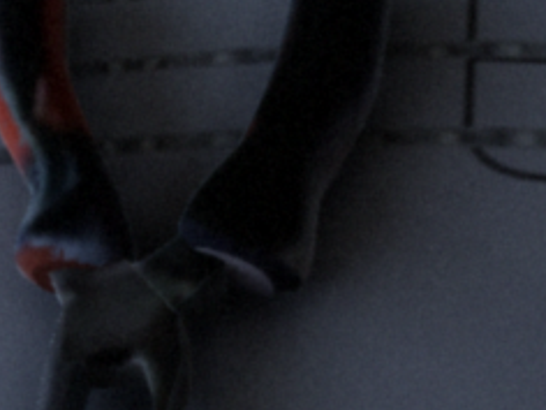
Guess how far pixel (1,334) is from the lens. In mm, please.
281
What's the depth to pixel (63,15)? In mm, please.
325
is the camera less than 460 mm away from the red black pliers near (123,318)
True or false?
true
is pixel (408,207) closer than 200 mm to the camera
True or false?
false
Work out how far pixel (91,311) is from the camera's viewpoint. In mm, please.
265
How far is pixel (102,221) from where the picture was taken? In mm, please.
273
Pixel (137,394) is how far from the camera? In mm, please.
272
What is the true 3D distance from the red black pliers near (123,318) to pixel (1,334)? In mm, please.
36
